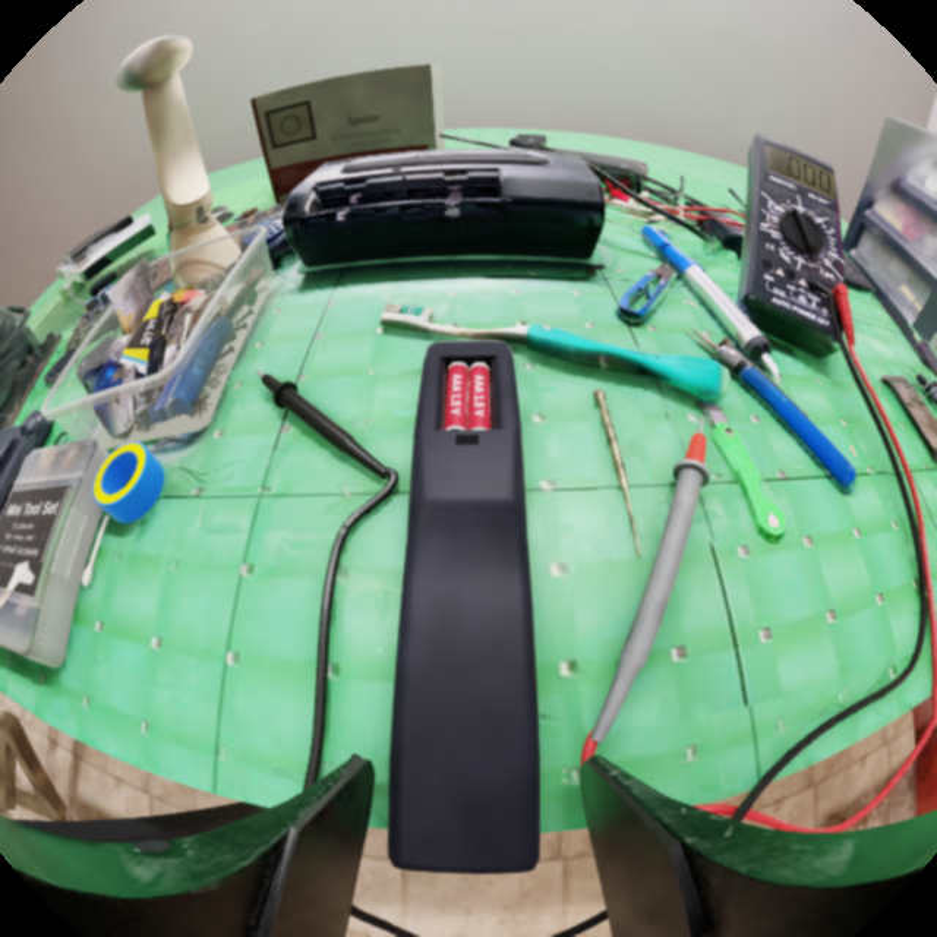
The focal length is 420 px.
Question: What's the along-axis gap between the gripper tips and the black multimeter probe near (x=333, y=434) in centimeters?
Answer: 11.5 cm

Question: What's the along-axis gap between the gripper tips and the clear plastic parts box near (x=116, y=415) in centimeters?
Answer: 10.9 cm

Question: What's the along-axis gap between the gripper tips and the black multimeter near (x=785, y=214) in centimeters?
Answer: 20.3 cm

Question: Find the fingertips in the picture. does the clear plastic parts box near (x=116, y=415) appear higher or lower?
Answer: higher

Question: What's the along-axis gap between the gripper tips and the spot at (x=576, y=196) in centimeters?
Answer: 22.6 cm

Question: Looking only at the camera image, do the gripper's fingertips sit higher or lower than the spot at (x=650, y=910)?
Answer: higher

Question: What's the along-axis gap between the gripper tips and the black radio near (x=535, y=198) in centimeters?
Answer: 22.5 cm

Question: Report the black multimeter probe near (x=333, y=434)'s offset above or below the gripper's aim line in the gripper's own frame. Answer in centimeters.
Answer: up 5.9 cm

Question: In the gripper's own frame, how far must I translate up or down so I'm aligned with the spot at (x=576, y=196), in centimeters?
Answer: up 19.8 cm

